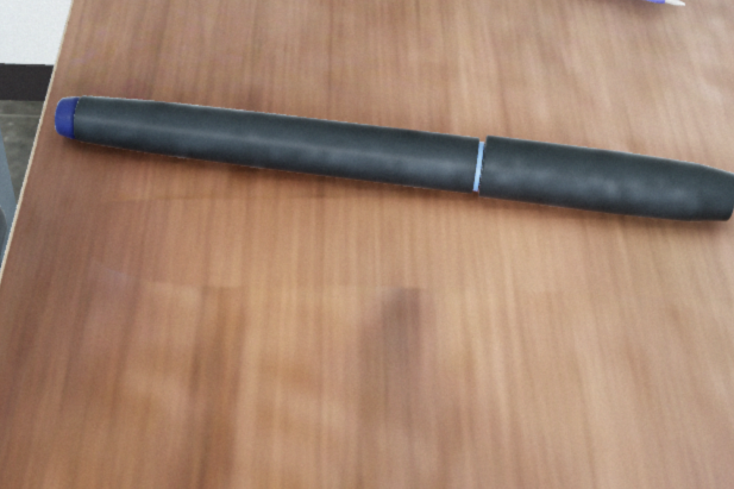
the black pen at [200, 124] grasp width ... 0.012 metres.
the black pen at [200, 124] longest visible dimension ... 0.095 metres.
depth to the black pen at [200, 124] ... 0.270 metres.
